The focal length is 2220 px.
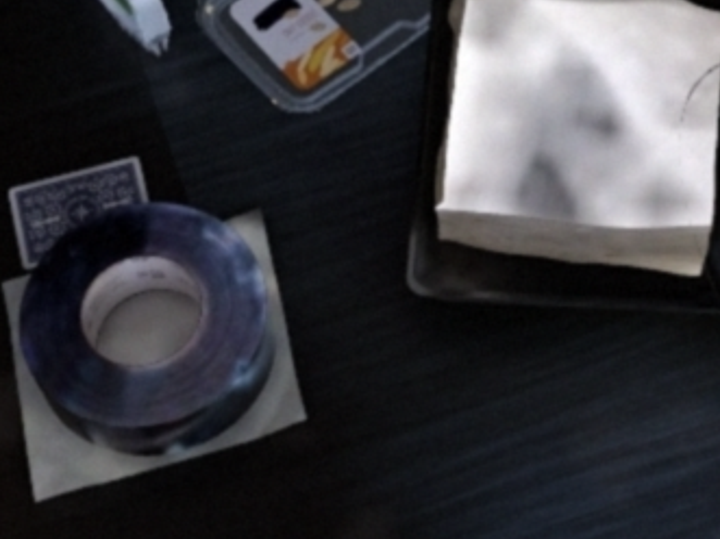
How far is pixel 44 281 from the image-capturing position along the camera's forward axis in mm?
1371

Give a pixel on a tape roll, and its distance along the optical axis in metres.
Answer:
(53, 342), 1.350 metres

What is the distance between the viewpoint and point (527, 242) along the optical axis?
53.22 inches

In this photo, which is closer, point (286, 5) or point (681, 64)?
point (681, 64)

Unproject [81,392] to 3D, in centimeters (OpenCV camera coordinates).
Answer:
(-16.7, 7.4, 133.3)

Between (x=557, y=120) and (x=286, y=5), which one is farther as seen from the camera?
(x=286, y=5)

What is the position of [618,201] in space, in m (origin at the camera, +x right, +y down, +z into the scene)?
(0.154, -0.041, 1.318)

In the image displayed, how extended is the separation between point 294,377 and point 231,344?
0.056m

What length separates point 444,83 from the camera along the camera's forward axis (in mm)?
1431

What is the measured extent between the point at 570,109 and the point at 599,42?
0.173ft

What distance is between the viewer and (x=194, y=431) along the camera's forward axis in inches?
52.79

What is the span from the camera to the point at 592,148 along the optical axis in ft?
4.385

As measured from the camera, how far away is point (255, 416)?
136.6 centimetres

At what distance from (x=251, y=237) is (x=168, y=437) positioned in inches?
6.09

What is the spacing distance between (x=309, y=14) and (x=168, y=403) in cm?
31.8

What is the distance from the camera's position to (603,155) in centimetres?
133.4

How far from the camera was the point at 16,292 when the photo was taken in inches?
55.89
